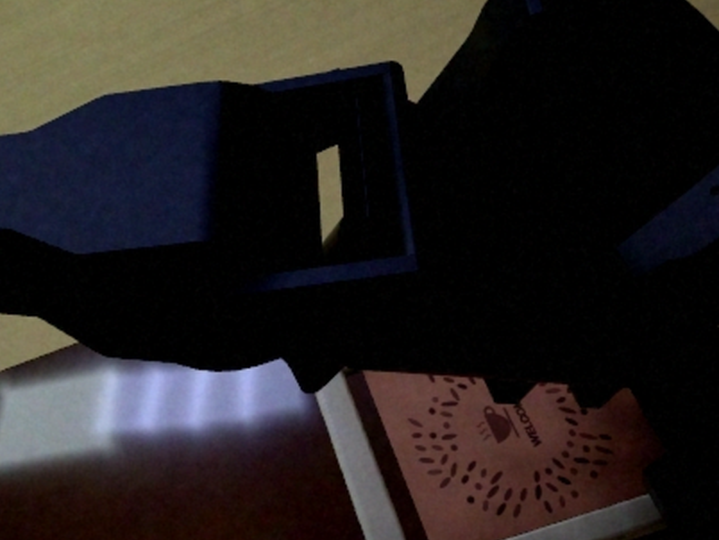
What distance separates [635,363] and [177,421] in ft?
1.066

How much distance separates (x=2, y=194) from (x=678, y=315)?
20.3 centimetres

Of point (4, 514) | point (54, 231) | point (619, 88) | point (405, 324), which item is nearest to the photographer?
point (619, 88)

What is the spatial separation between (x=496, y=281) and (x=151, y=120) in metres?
0.107

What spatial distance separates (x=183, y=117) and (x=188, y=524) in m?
0.325

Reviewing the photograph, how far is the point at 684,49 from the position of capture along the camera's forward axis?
0.189 metres

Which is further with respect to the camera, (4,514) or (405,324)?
(4,514)

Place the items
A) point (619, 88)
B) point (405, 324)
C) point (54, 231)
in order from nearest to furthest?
point (619, 88) < point (54, 231) < point (405, 324)

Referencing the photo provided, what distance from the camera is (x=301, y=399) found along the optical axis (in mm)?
498

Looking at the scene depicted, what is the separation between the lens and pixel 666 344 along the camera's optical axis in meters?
0.277

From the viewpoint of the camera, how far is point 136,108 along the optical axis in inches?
8.55

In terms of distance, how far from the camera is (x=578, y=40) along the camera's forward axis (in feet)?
0.568

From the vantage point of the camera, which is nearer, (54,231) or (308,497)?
(54,231)

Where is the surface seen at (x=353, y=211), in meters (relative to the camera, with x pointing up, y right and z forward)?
(0.015, -0.002, 0.206)

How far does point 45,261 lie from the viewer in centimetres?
19.4

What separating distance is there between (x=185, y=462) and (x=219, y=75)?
1690mm

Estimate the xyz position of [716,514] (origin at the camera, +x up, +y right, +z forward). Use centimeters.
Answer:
(-7.6, 11.1, 25.4)

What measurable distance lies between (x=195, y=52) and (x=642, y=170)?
6.881ft

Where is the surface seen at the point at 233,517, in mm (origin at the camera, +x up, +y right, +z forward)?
(-147, -75, 462)

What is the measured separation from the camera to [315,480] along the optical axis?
463 millimetres

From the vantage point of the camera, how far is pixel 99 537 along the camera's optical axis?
0.478 m

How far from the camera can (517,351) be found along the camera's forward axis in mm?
248

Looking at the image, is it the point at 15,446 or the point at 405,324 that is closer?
the point at 405,324
